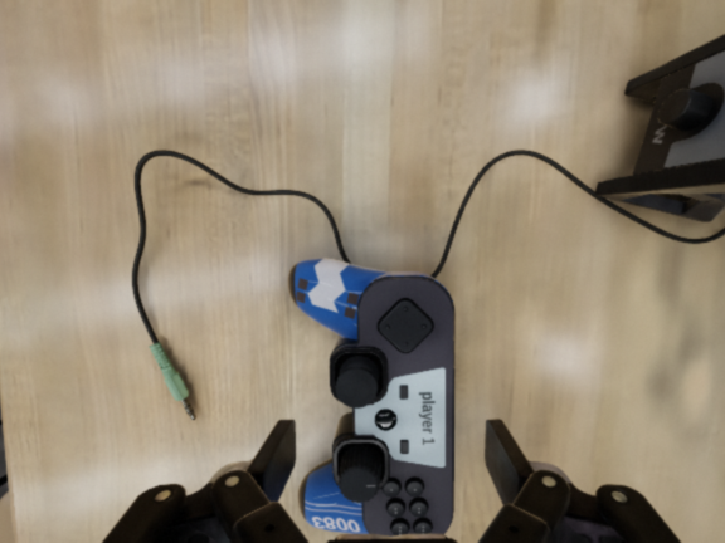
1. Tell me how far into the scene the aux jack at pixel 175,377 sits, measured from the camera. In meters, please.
The camera is separated from the aux jack at pixel 175,377 by 0.21 meters.
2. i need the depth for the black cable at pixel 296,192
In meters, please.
The z-distance from the camera to the black cable at pixel 296,192 is 0.20 meters.
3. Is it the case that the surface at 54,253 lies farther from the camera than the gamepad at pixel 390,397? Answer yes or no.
yes
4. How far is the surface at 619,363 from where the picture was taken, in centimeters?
The distance from the camera to the surface at 619,363 is 20 centimeters.
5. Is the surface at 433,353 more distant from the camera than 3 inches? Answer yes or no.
yes
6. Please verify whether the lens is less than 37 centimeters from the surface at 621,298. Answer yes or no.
yes
